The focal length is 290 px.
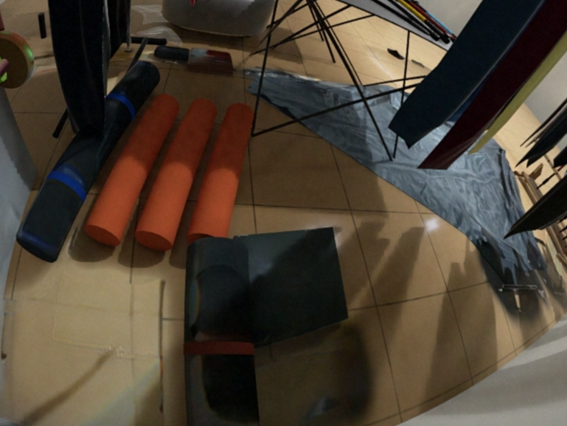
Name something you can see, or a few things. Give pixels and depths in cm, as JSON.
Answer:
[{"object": "rolled black mat", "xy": [222, 382], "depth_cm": 42.3}, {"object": "orange rolled mat", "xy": [207, 205], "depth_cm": 63.9}]

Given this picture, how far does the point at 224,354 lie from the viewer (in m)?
0.449

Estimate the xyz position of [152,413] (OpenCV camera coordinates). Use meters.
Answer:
(-0.258, 0.400, 0.449)

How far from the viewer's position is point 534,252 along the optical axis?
3.703ft

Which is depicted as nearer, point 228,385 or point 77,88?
point 228,385

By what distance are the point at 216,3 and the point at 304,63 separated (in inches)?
20.54

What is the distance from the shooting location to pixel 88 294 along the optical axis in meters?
0.525

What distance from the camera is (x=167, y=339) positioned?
541 millimetres

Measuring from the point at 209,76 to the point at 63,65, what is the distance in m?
0.650

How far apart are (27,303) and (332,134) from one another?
1.075 m

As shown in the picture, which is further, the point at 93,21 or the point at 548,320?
the point at 548,320

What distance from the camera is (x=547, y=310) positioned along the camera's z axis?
0.947 meters

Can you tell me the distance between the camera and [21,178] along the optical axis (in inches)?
20.68

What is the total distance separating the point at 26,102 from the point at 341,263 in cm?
117.9

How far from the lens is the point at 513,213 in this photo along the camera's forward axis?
117.5 cm

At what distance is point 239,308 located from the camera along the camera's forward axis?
51.2 cm

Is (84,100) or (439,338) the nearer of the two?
(84,100)

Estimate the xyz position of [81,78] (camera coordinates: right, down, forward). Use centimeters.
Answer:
(-45.0, -28.6, 49.1)
